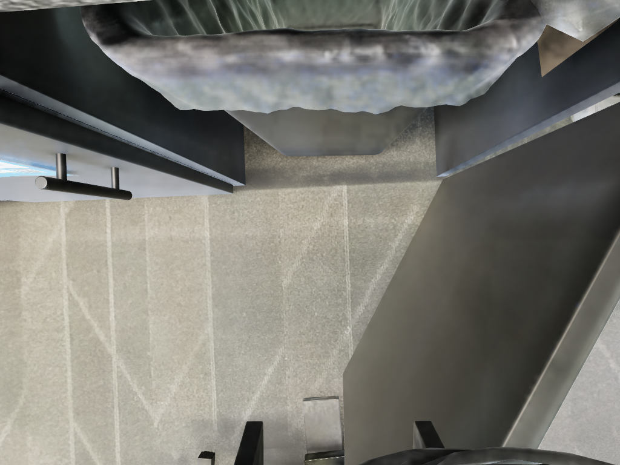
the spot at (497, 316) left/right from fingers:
0.140 m right
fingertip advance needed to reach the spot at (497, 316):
0.163 m
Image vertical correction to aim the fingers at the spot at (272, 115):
up
